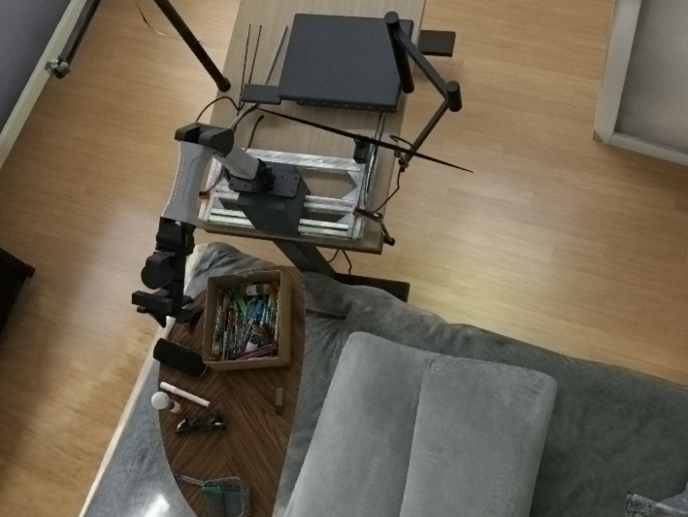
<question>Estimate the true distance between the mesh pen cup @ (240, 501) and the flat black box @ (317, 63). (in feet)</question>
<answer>4.3ft.</answer>
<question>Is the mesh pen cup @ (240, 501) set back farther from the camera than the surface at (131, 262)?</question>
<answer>No.</answer>
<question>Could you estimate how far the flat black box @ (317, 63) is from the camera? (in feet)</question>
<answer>8.5ft.</answer>
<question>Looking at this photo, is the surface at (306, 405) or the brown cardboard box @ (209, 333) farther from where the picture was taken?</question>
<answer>The surface at (306, 405).</answer>
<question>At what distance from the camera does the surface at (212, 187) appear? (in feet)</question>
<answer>8.4ft.</answer>
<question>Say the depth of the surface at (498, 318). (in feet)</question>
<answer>10.2ft.</answer>
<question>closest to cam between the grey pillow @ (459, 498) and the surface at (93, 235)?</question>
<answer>The grey pillow @ (459, 498).</answer>
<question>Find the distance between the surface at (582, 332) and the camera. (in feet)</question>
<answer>9.9ft.</answer>
